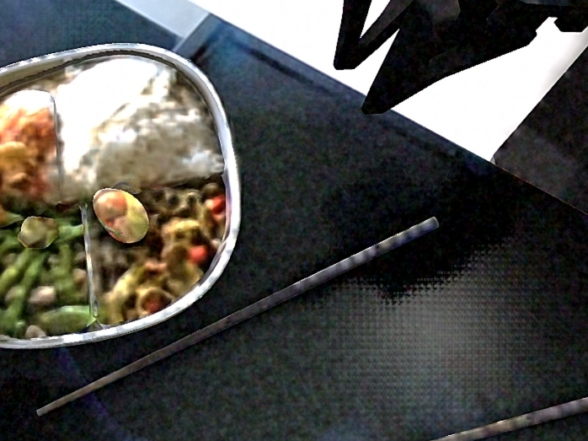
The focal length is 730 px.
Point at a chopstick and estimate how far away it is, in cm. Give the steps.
Pixel: (328, 272)
Opposite edges: (37, 413), (438, 221)
Size in the image = √((438 − 37)² + (413 − 221)²) = 445 px
Physical size ≈ 24.5 cm
Depth = focal length × physical size / size in the image = 730 × 24.5 / 445 = 40.2 cm
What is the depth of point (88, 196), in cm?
40.4
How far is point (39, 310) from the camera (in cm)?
38.3
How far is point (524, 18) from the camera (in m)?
0.27
